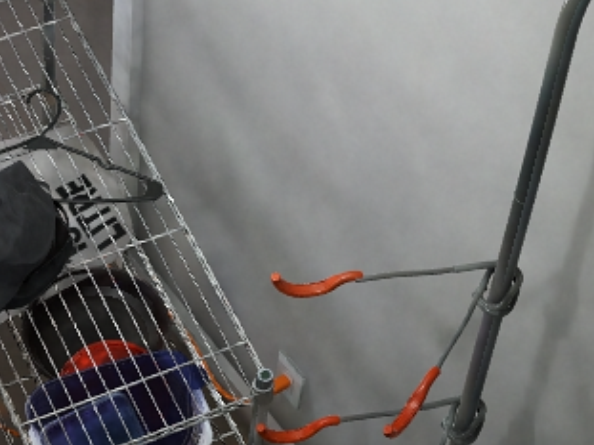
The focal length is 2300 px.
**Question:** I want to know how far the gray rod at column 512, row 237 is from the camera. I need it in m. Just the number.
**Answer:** 3.13

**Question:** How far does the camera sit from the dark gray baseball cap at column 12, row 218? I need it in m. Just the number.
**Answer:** 3.59

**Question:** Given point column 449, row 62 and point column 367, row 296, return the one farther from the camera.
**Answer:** point column 367, row 296

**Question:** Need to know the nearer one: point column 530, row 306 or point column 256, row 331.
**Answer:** point column 530, row 306

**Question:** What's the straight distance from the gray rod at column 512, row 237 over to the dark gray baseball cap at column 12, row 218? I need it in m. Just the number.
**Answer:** 0.87

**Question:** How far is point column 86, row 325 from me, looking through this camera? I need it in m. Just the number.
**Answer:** 4.02

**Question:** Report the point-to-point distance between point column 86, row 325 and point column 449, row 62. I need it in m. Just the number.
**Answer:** 0.98

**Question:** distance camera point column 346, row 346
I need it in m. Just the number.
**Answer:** 4.18

